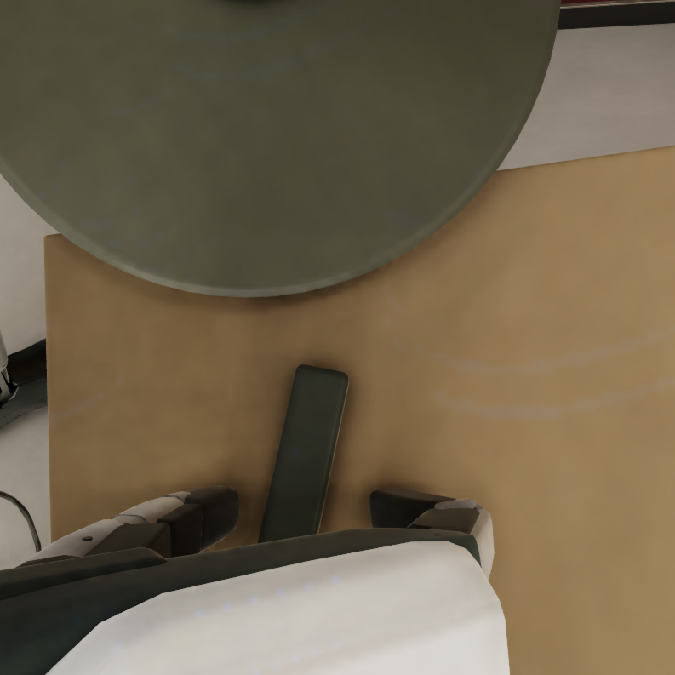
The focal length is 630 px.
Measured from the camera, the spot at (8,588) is 106 mm away.
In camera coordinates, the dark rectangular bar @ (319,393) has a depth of 227 mm.
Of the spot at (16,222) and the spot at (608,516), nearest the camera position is the spot at (608,516).
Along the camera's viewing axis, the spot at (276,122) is 204 mm out.
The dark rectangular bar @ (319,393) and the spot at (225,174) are 81 mm apart.
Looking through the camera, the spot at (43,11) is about 195 mm away.
